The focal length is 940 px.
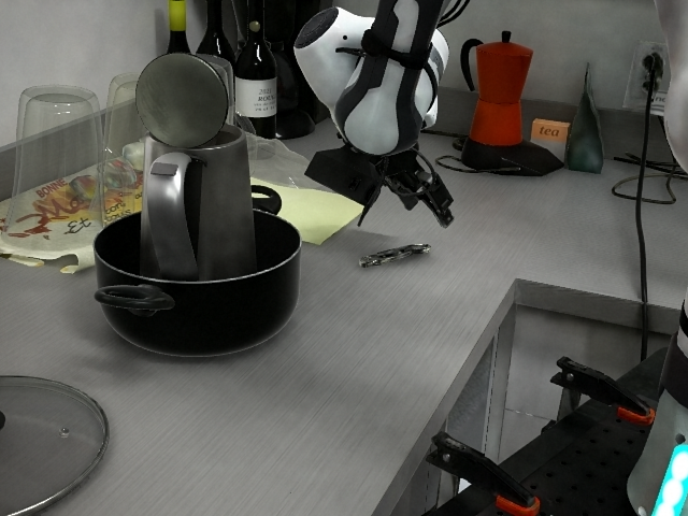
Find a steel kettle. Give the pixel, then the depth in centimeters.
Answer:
(190, 108), 100.8 centimeters

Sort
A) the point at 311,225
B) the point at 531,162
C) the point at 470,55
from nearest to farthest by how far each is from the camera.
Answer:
1. the point at 311,225
2. the point at 531,162
3. the point at 470,55

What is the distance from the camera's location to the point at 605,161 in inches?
71.38

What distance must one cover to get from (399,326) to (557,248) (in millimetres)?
365

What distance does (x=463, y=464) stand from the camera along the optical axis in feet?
2.63

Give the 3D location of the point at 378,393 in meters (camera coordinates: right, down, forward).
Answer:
(0.038, 0.147, 1.010)

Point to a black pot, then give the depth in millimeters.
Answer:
[188,309], 1016 millimeters

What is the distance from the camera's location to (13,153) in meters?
1.44

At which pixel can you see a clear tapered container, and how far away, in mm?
(48, 216), 1299 mm

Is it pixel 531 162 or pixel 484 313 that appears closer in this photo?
pixel 484 313

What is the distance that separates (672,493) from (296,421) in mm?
397

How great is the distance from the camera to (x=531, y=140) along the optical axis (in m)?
1.80

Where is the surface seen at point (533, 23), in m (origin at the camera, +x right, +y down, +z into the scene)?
(0.367, -0.455, 1.807)

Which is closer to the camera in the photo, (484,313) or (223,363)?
(223,363)

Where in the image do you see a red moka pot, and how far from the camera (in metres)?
(496,58), 1.652 metres

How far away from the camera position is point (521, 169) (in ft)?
5.57

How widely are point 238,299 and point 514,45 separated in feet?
2.89

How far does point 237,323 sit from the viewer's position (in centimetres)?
103.8

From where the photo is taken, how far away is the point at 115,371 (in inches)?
40.70

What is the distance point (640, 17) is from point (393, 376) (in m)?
1.02

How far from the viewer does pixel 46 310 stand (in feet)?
3.81
